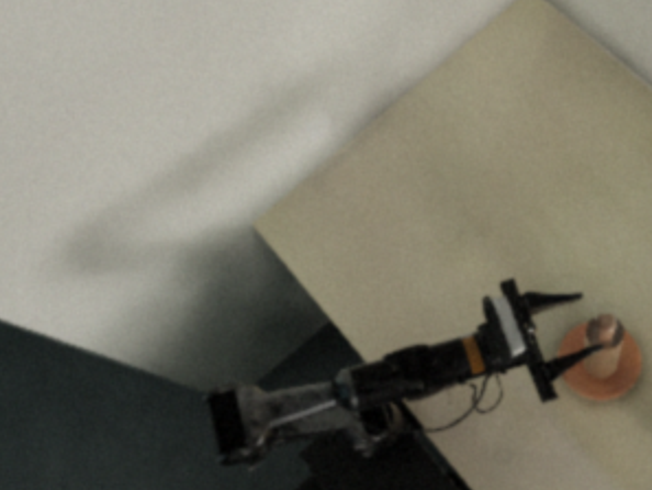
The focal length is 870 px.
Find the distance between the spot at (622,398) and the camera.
1.44 m.

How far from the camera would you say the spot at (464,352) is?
1.13 m.

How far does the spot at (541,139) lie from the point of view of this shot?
1.60 m.

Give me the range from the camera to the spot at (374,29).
1.46 m.

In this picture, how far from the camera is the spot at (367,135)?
1.69 m.

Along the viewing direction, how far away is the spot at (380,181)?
1.66 m.

